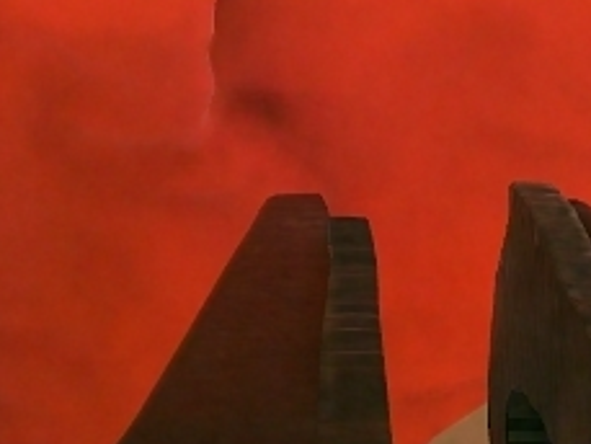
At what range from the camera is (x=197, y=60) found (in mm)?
152

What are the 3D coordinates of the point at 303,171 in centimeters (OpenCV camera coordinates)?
(0.1, -0.7, 19.8)

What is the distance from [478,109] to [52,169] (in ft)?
0.21

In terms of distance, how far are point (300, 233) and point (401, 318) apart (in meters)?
0.15

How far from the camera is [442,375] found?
0.23 m

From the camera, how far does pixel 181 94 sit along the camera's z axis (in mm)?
157

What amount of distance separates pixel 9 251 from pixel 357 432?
134mm

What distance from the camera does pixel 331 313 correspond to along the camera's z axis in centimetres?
6.3

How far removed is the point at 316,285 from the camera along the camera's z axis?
6.9 centimetres

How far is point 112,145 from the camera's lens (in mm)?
171

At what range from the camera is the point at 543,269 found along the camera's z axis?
2.74 inches

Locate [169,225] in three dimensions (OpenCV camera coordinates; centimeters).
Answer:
(-1.7, 0.1, 18.9)

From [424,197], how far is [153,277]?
44 millimetres

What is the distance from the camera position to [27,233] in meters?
0.18

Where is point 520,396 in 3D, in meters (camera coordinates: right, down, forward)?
(0.012, 0.010, 0.078)

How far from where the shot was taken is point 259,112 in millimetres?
190

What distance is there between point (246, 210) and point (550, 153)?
0.05 metres
